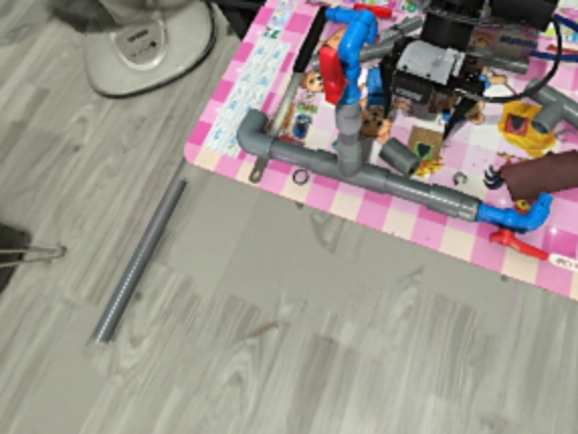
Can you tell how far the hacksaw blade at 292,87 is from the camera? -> 23.6 inches
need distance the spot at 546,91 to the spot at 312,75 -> 12.8 inches
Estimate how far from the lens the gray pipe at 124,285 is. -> 35.9 inches
